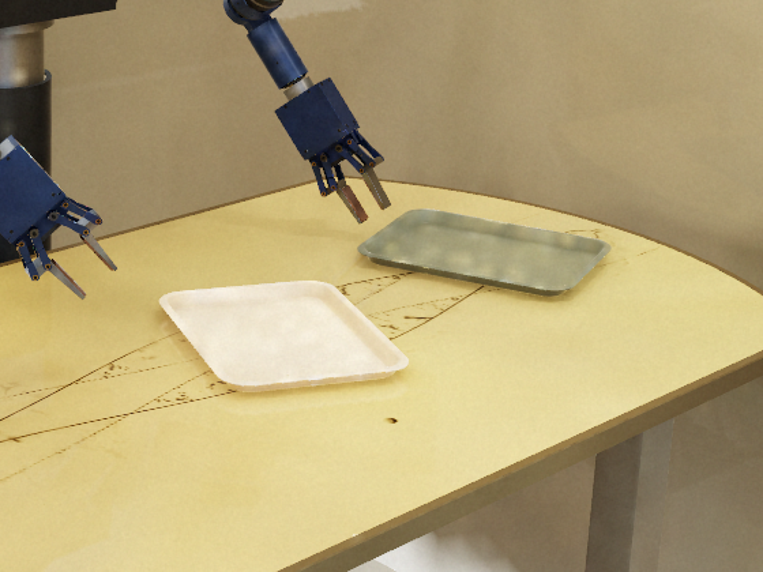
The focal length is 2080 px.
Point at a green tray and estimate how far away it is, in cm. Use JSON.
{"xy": [555, 273], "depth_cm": 278.3}
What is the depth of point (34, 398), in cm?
230.0
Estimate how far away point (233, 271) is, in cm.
272.2
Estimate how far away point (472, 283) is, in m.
2.730
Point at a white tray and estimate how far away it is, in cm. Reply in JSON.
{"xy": [307, 318], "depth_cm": 257.4}
